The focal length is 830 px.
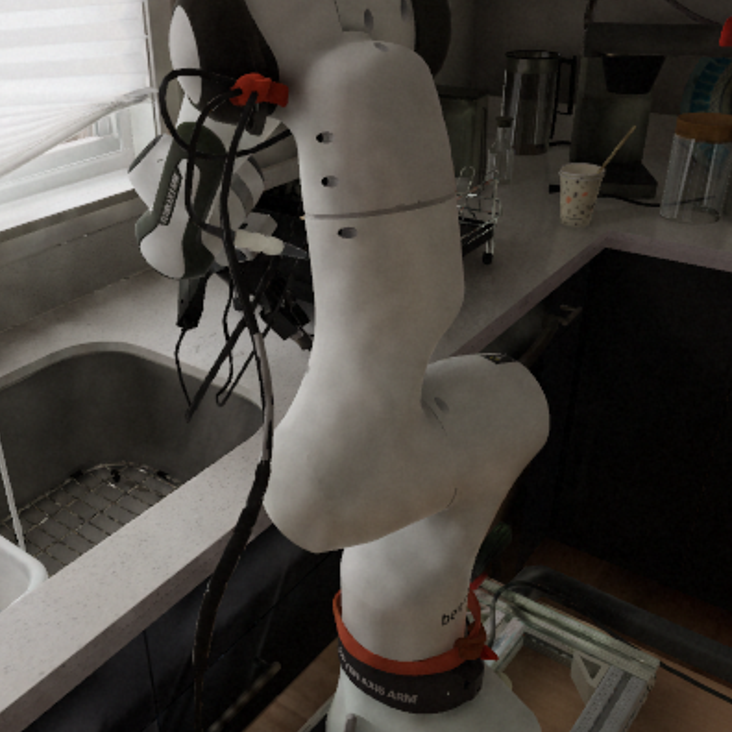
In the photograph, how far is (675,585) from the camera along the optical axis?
212.5 centimetres

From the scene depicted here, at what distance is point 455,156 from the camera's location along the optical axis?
1.903 m

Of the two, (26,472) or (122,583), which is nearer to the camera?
(122,583)

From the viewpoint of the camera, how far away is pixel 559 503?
215.9 cm

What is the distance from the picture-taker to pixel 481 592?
1.008 meters

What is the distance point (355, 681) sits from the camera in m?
0.734

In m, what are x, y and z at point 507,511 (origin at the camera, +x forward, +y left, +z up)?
(1.742, -0.287, -0.298)

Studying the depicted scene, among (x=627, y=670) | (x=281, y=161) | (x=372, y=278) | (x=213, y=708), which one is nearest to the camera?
(x=372, y=278)

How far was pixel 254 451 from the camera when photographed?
102.1 centimetres

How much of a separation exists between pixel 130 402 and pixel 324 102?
2.917ft

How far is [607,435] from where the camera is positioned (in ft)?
6.494

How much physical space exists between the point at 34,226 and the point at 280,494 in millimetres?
877

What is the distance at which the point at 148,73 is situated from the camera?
1.431m

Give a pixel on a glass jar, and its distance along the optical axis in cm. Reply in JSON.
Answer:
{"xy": [719, 141], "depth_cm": 167.3}

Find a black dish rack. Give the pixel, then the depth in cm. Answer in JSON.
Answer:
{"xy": [487, 233], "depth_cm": 153.1}

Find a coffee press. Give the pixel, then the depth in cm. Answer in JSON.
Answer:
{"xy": [529, 82], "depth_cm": 215.2}

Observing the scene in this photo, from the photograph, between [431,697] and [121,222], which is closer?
[431,697]

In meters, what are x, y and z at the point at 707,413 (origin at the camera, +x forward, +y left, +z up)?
(1.826, -0.714, -0.099)

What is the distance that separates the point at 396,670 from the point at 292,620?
439 millimetres

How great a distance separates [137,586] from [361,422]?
0.369 meters

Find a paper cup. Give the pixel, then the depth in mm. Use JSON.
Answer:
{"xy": [583, 182], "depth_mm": 1697}
